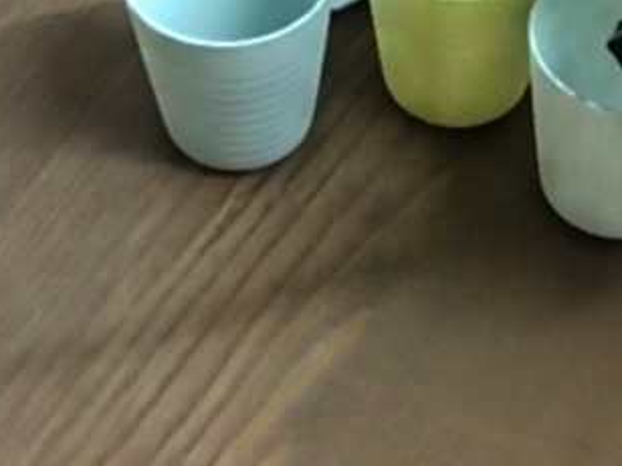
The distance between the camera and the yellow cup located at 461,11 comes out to 65.9 cm.
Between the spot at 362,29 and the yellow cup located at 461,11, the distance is 10.9 cm.
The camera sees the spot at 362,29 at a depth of 76.3 cm.
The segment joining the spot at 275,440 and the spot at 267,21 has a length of 17.2 cm.
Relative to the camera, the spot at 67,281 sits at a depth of 69.1 cm.
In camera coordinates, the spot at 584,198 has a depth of 67.3 cm.
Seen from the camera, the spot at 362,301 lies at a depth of 68.2 cm.
